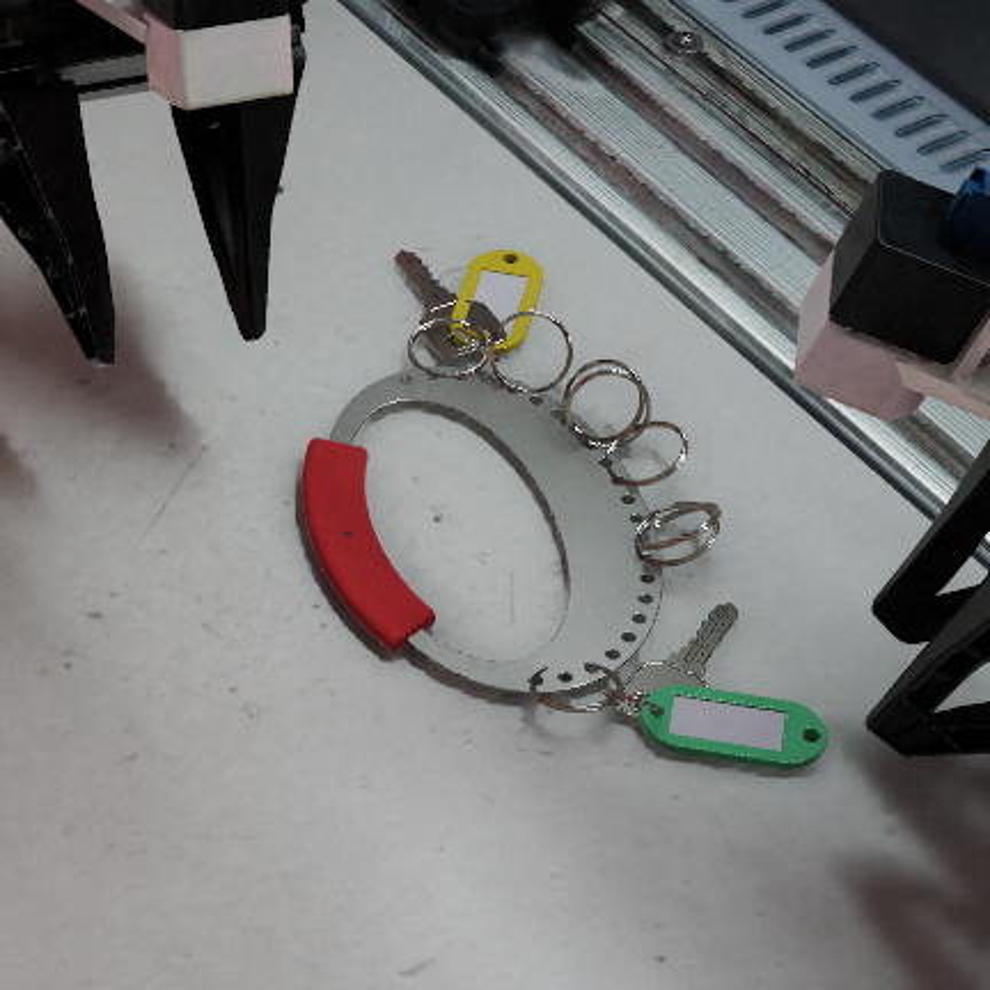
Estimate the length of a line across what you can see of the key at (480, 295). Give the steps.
Actual size ≈ 3.5 cm
Endpoints: (419, 295), (538, 295)
Size in the image = 538 - 419 = 119 px
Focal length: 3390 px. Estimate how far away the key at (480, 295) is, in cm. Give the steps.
Distance from the camera = focal length * actual size / size in the image = 3390 * 3.5 / 119 = 99.7 cm
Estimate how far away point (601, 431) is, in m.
0.968
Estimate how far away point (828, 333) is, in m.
0.767
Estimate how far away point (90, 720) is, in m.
0.887
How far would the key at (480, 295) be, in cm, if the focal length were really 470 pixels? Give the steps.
Distance from the camera = focal length * actual size / size in the image = 470 * 3.5 / 119 = 13.8 cm
